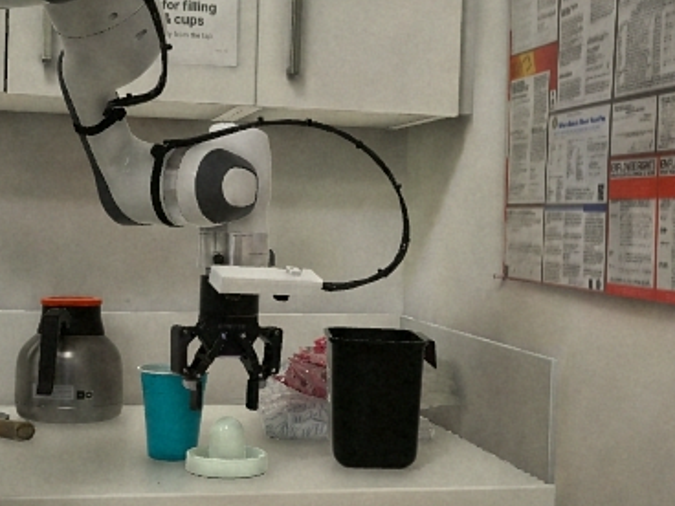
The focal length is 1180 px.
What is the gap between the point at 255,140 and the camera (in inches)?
55.85

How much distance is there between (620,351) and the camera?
50.90 inches

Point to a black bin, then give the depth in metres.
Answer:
(360, 431), 1.476 metres

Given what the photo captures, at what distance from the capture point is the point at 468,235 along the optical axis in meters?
1.75

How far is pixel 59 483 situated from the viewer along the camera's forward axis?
1359mm

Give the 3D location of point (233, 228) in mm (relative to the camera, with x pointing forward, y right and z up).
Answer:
(1409, -125, 30)

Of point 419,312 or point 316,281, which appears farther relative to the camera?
point 419,312

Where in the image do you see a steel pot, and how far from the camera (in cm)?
(83, 380), 172.8 cm

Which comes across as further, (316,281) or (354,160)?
(354,160)

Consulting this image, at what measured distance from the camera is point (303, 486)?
1386mm

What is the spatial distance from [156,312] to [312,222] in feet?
1.00

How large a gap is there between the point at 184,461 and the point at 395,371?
0.30 metres

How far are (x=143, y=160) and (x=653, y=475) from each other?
658 mm

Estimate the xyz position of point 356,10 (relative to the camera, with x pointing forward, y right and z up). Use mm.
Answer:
(1685, 27, 349)

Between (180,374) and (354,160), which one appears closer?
(180,374)

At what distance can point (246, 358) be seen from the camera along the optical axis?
1.46 m

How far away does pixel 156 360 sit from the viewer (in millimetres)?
1937

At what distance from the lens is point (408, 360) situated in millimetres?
1473

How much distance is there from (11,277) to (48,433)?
0.34 meters
